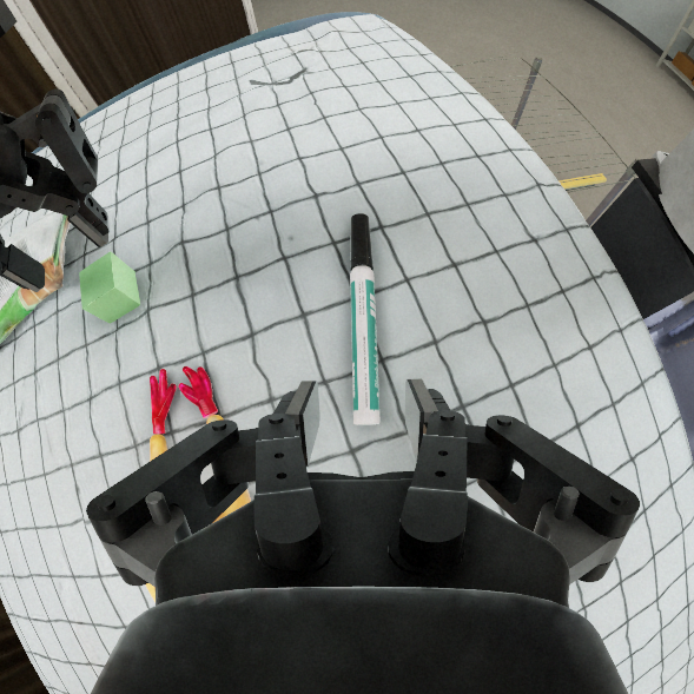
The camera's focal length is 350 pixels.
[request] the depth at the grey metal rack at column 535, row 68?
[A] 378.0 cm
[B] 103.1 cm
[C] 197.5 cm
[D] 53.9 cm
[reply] D
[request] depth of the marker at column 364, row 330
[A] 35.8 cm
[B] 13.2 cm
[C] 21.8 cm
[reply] C
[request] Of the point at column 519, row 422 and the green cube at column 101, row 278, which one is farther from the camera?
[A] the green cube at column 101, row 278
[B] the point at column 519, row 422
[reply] A
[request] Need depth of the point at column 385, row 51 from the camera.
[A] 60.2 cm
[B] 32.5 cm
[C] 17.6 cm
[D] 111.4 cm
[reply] B
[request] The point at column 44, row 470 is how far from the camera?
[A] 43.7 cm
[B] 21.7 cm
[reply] B
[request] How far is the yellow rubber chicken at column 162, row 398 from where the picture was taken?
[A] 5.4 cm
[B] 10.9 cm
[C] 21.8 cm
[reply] C
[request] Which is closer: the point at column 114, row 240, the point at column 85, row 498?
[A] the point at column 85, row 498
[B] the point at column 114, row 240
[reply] A
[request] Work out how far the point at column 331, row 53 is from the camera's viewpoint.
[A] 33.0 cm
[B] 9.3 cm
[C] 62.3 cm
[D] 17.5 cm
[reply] A
